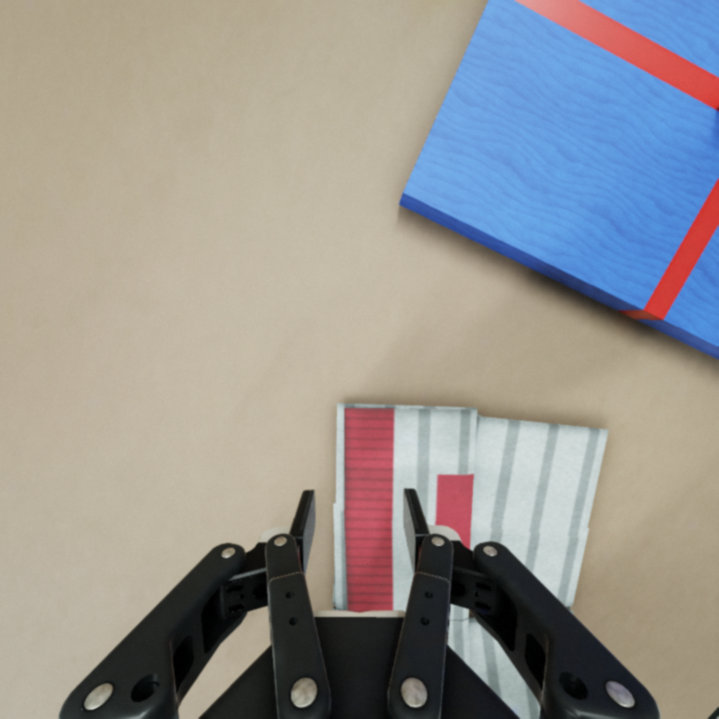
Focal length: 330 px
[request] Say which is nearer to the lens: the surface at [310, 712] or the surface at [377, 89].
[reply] The surface at [310, 712].
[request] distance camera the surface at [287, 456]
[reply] 227 mm.
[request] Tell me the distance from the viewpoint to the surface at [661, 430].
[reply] 225 mm.
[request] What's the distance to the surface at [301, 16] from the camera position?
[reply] 189 mm.
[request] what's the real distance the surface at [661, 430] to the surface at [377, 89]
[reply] 290 mm.
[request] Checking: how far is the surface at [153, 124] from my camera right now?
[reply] 196 mm.
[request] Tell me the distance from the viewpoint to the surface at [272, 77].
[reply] 193 mm.
